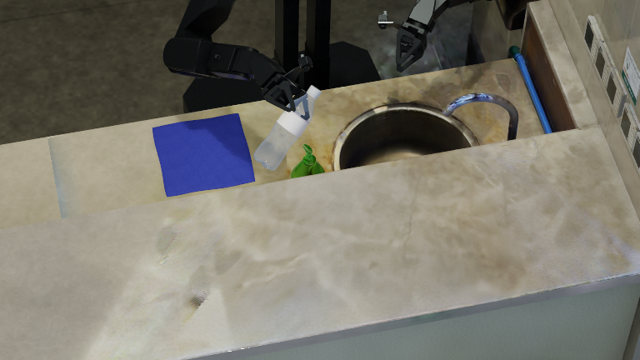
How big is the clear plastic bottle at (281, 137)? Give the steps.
Physical size ≈ 20.7 cm
Edge pixels: (262, 165), (311, 95)
Apparent size = √((311 - 262)² + (165 - 95)²) = 85 px
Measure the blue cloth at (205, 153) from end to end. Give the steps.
Physical size ≈ 23.5 cm
Edge pixels: (160, 163), (248, 145)
Apparent size = √((248 - 160)² + (163 - 145)²) = 90 px
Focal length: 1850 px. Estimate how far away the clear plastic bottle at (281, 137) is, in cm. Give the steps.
Depth = focal length · physical size / apparent size = 1850 · 20.7 / 85 = 450.5 cm
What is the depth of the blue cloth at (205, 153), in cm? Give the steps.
Depth = focal length · physical size / apparent size = 1850 · 23.5 / 90 = 483.1 cm
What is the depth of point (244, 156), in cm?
482.1
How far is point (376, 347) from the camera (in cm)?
445.6
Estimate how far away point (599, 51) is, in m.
4.48
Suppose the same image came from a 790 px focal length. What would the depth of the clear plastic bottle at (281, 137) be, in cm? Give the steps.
Depth = focal length · physical size / apparent size = 790 · 20.7 / 85 = 192.4 cm
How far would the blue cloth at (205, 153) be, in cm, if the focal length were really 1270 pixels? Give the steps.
Depth = focal length · physical size / apparent size = 1270 · 23.5 / 90 = 331.6 cm
